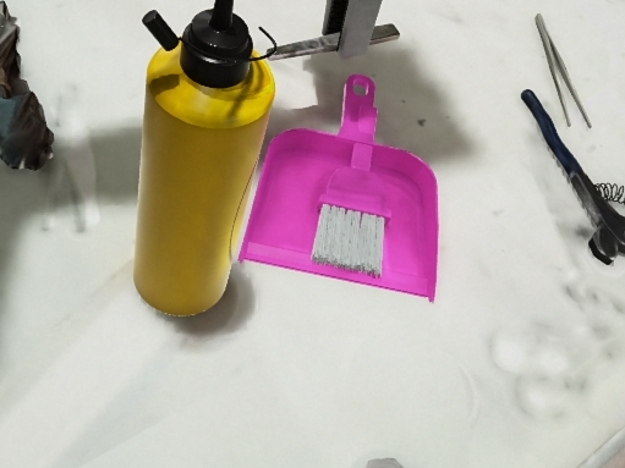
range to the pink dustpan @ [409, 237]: 23 in
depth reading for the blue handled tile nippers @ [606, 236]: 24 in
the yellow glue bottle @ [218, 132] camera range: 14 in
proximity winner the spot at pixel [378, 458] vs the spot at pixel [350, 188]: the spot at pixel [378, 458]
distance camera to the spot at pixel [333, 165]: 24 in
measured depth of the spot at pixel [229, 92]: 14 in
